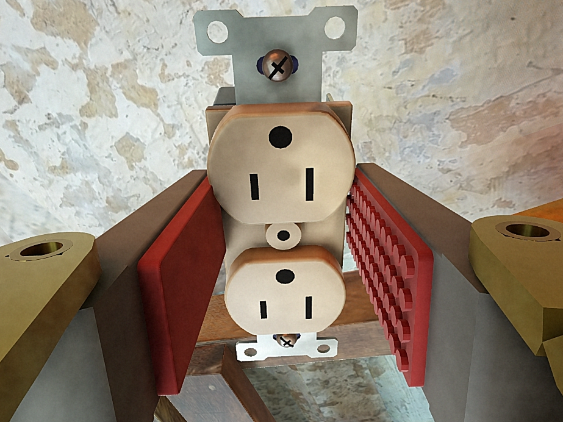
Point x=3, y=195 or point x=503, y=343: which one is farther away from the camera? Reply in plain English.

I think point x=3, y=195.

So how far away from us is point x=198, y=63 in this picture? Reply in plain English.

I'd estimate 267 mm.

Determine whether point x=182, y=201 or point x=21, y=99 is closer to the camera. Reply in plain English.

Should be point x=182, y=201.

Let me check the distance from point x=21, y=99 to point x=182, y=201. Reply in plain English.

It's about 270 mm.

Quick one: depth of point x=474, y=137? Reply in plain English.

Depth: 288 mm.

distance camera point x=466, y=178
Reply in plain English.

It's 304 mm away.

